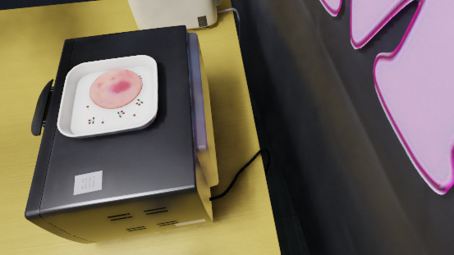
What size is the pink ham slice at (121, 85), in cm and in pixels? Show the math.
Physical size ≈ 8.3 cm
Edge pixels: (91, 100), (139, 77)
Size in the image = √((139 − 91)² + (100 − 77)²) = 53 px
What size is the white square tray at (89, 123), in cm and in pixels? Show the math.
Physical size ≈ 14.9 cm
Edge pixels: (60, 103), (158, 90)
Size in the image = √((158 − 60)² + (103 − 90)²) = 99 px
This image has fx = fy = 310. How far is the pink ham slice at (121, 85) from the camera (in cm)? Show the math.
Distance from the camera = focal length × physical size / size in the image = 310 × 8.3 / 53 = 48.5 cm
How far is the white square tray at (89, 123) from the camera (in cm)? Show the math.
Distance from the camera = focal length × physical size / size in the image = 310 × 14.9 / 99 = 46.7 cm
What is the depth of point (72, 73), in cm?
50.5
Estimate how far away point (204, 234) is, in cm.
57.8
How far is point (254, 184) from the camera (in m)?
0.629
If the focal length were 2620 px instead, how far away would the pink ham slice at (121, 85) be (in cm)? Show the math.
Distance from the camera = focal length × physical size / size in the image = 2620 × 8.3 / 53 = 410.3 cm
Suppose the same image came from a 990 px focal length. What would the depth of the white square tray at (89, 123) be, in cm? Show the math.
Distance from the camera = focal length × physical size / size in the image = 990 × 14.9 / 99 = 149.0 cm
